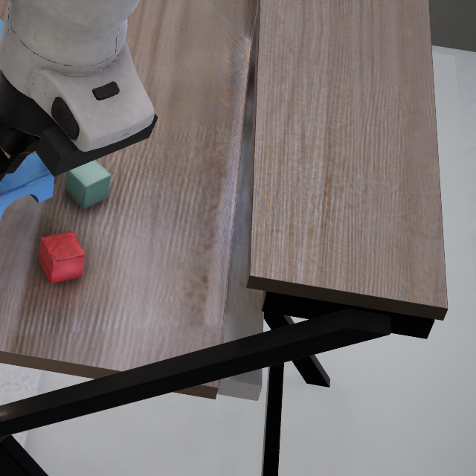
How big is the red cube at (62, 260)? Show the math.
Real span ≈ 4.0 cm
Opposite edges: (57, 234), (67, 280)
Span in the image = √((67 - 57)² + (280 - 234)²) = 47 px
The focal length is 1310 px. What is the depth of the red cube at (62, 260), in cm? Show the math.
Distance from the camera = focal length · real span / span in the image = 1310 · 4.0 / 47 = 111.5 cm
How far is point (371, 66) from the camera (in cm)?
114.1
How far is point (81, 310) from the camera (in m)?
1.092
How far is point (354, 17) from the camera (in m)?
1.190
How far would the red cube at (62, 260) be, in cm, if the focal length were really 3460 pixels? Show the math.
Distance from the camera = focal length · real span / span in the image = 3460 · 4.0 / 47 = 294.5 cm
